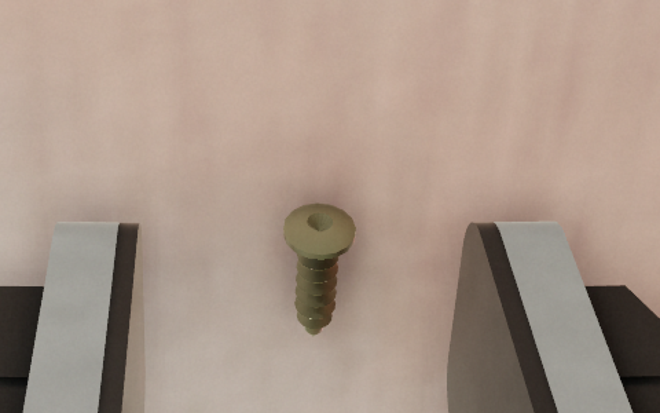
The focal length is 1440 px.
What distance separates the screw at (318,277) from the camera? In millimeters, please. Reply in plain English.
125 mm, roughly.

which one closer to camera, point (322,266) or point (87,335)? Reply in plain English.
That's point (87,335).

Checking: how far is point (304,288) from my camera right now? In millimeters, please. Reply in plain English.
Close to 127 mm.

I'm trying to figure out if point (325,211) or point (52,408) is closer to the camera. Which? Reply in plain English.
Point (52,408) is the nearer one.

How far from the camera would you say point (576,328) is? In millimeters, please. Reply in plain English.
Estimated at 106 mm.

